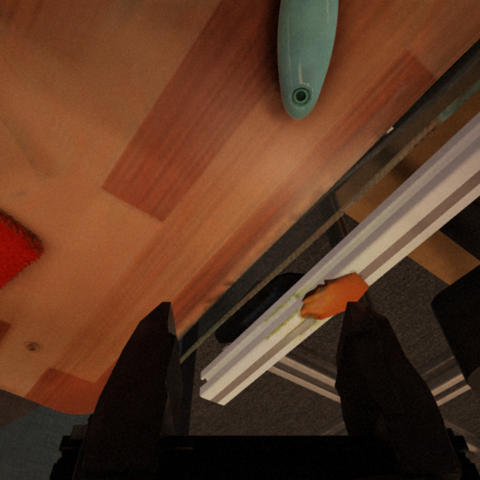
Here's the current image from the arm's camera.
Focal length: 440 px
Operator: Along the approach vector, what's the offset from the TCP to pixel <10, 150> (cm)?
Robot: 6.6 cm
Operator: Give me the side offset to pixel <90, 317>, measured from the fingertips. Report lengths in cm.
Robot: 8.5 cm left
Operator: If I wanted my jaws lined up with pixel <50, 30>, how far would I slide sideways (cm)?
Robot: 6.8 cm left
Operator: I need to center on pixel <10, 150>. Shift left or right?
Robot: left
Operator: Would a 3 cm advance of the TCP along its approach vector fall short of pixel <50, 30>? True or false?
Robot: true
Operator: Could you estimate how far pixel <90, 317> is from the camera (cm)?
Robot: 23.4 cm
